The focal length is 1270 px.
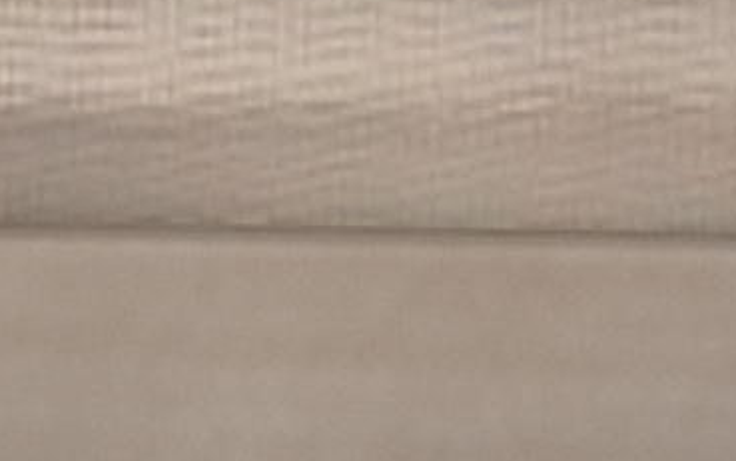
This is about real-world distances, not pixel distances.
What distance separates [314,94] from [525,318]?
0.03m

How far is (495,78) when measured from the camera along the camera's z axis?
4.40 inches

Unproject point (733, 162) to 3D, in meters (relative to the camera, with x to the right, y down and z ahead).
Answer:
(0.032, -0.006, 0.109)

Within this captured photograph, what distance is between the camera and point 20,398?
0.10 metres

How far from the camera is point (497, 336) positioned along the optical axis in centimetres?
9.6

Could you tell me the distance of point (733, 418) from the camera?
0.09 m

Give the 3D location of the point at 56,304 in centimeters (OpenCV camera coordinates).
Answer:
(-2.3, 0.6, 10.0)

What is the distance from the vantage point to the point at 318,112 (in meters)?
0.11

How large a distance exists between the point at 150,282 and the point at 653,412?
3.9 centimetres

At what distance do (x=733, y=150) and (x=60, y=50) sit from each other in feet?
0.20

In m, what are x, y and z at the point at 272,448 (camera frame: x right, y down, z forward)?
(-0.007, 0.017, 0.098)

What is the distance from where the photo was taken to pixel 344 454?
98 mm

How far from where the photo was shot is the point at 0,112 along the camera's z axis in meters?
0.12

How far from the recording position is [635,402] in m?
0.10

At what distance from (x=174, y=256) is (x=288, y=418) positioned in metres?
0.01

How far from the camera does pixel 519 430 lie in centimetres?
9.6
